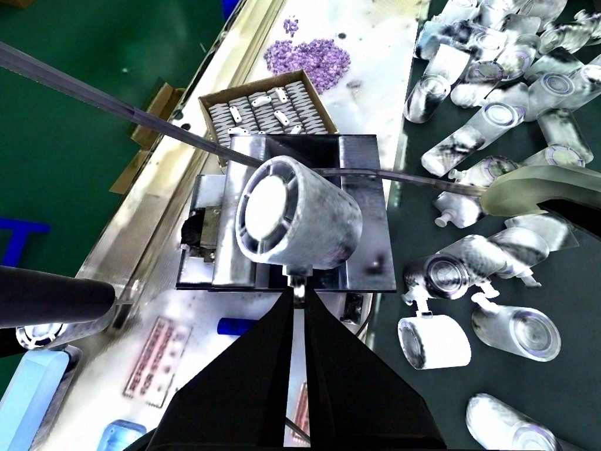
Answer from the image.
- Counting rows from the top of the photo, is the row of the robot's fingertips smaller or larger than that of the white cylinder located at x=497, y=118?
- The row number is larger for the robot's fingertips.
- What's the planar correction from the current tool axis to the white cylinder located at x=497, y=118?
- Shift 0.303 m to the right and 0.113 m up.
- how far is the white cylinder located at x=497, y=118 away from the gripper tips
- Something like 0.412 m.
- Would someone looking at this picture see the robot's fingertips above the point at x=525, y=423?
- Yes.
